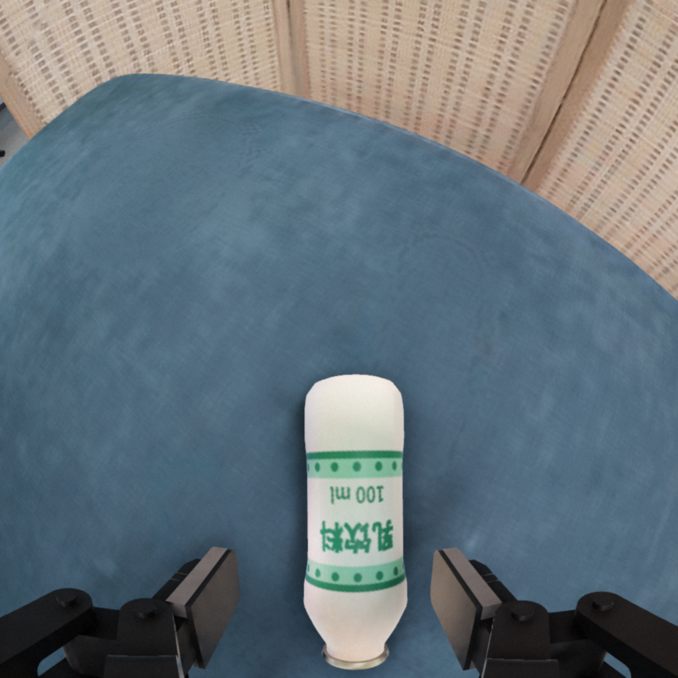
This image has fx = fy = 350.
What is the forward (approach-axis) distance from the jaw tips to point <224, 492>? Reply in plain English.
Something like 4.4 cm.
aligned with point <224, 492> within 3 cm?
no
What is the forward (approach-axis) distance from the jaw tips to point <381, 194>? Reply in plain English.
8.4 cm along the approach axis.
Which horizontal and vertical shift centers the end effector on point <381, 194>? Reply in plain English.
I'd say 2.7 cm to the right and 17.9 cm up.
